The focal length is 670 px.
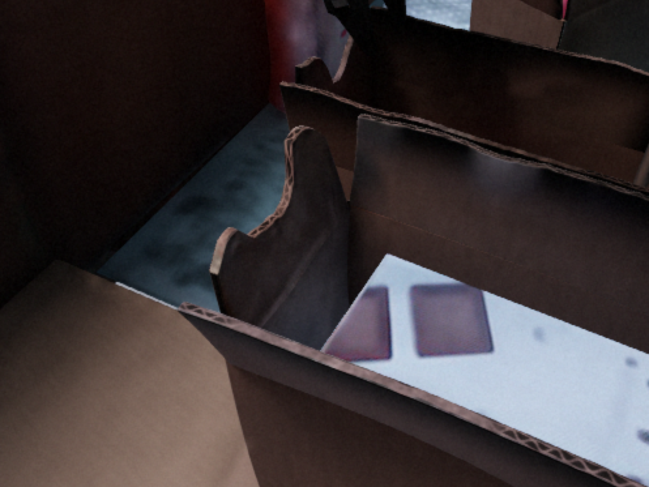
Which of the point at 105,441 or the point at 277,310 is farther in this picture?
the point at 105,441

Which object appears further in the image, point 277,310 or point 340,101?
point 340,101

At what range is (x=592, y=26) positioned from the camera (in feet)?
1.84

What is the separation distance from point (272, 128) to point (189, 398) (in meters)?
0.33

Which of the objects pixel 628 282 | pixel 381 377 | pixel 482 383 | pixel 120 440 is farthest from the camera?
pixel 120 440

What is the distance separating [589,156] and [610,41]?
209 millimetres

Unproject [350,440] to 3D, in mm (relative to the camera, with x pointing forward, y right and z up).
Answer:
(276, 11, -80)

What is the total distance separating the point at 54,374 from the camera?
17.61 inches

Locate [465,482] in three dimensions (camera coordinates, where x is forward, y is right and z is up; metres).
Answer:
(0.253, 0.054, -0.090)

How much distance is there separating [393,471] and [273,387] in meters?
0.06

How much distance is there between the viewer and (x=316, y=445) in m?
0.29

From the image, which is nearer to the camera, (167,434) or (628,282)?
(628,282)

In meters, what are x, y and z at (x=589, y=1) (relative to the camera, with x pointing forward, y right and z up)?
(0.540, 0.225, 0.206)

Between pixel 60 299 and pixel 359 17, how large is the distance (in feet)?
0.94

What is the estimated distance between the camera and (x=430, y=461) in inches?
10.10

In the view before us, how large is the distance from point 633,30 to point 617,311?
0.43 m

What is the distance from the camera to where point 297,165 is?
29.5 centimetres

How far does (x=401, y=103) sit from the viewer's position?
505 millimetres

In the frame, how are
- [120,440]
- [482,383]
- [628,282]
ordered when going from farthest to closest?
[120,440] → [628,282] → [482,383]

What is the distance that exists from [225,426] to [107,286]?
147 millimetres

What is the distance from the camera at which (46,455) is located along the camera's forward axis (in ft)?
1.34

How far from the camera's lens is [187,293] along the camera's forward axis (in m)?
0.54

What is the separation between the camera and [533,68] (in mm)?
431
